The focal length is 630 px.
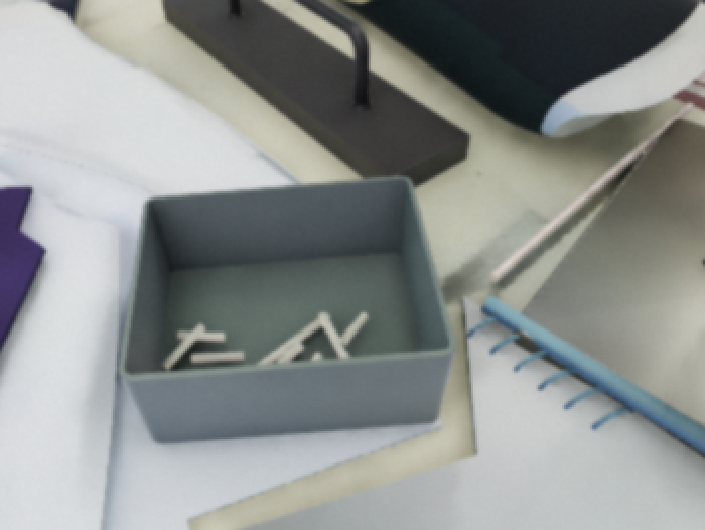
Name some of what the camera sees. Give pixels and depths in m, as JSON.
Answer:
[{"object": "small grey box", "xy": [254, 279], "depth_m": 0.287}, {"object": "white sheet", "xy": [37, 63], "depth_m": 0.396}, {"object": "long dark weight", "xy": [393, 140], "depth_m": 0.337}]

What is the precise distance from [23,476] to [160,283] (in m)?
0.09

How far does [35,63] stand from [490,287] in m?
0.32

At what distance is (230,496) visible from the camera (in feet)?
0.73

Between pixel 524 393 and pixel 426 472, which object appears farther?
pixel 524 393

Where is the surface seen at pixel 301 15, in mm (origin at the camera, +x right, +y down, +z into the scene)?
(-39, -183, 464)

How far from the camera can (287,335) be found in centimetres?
26.6

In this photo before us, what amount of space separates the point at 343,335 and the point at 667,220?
0.16m

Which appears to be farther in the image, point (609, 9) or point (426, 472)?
point (609, 9)

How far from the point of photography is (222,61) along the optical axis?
41.3 centimetres

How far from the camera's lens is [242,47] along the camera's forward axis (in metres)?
0.40

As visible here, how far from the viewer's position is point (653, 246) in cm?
28.7

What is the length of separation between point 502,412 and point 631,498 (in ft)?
0.16

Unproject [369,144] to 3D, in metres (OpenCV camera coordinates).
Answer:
(0.008, -0.063, 0.335)

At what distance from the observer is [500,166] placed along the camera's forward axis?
350 millimetres

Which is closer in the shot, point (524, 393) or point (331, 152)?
point (524, 393)

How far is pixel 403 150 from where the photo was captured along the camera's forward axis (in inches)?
13.04

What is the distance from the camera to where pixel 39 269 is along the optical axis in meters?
0.28
